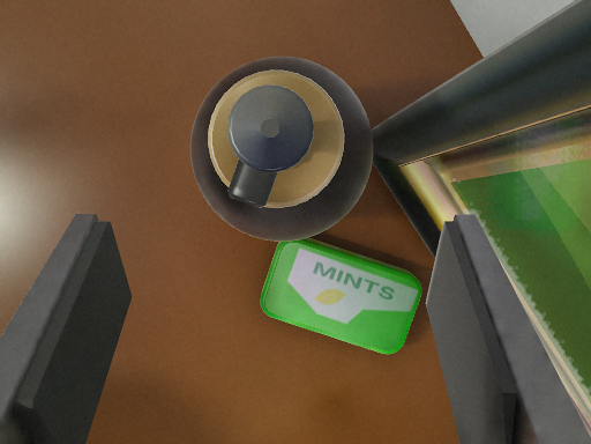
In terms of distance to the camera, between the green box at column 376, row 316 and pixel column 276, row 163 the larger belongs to the green box at column 376, row 316.
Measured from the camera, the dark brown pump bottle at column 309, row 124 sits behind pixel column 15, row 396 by 3.6 centimetres.
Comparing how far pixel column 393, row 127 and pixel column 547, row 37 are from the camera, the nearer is pixel column 547, row 37.
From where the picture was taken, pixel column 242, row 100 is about 11.1 centimetres away.
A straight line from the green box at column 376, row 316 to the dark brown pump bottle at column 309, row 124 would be 21.1 centimetres long.
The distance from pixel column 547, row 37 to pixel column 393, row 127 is 12.1 centimetres.
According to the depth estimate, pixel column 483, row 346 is 8.3 centimetres from the camera.
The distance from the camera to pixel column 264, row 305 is 30.4 centimetres.
